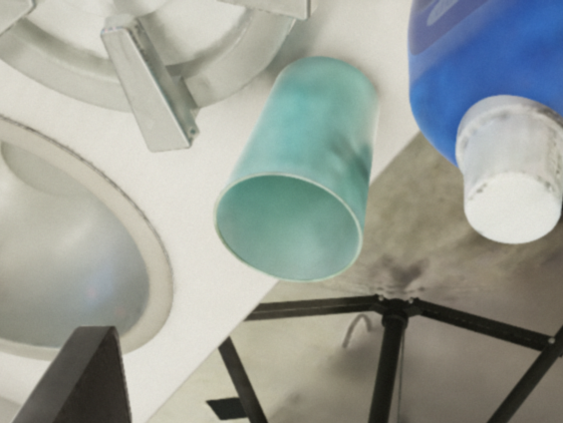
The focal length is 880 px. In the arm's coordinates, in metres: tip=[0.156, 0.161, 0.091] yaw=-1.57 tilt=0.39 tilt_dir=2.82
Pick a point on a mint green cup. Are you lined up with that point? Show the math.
Mint green cup: at (268, 207)
Spot straight below the gripper: (411, 78)
Offset right in the picture ≈ -0.053 m
Offset up in the picture ≈ -0.086 m
Picture right, in the arm's axes = (cos(yaw), sin(yaw)) = (cos(-1.57), sin(-1.57)) = (0.001, -1.000)
Picture up, in the arm's axes = (-sin(yaw), cos(yaw)) = (1.000, 0.001)
Move = offset right · picture right + offset up · picture up = -0.053 · (0.001, -1.000) + (-0.086) · (1.000, 0.001) = (-0.086, 0.053) m
Target = tip + move = (0.156, 0.161) + (-0.086, 0.053) = (0.070, 0.214) m
Length of the move = √((-0.086)² + 0.053²) = 0.101 m
Lined up (within 0.02 m)? 0.101 ≥ 0.02, so no
